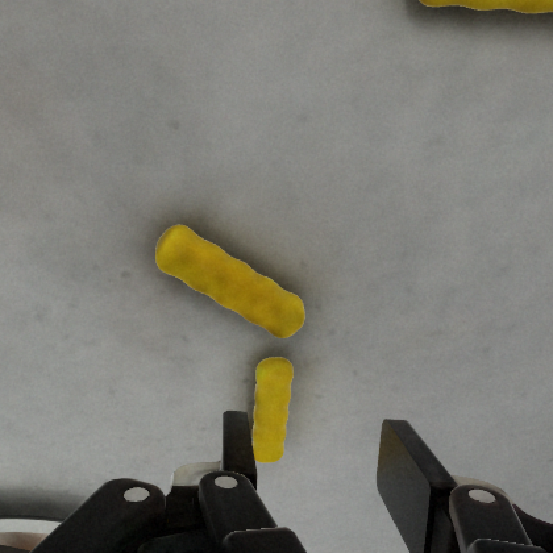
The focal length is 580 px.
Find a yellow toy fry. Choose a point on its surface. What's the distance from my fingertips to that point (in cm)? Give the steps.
Where the fingertips would meet: at (310, 445), depth ≈ 16.6 cm
Yellow toy fry: at (266, 420), depth ≈ 21.1 cm
Forward = object depth − fingertip depth = 21.1 − 16.6 = 4.5 cm
Right of the fingertips ≈ -0.7 cm
Down from the fingertips ≈ 0.4 cm
Straight-line distance = √(forward² + right² + down²) = √(4.5² + (-0.7)² + 0.4²) = 4.6 cm
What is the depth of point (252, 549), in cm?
9.1
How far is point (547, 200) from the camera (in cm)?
16.7
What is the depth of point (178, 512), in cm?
11.7
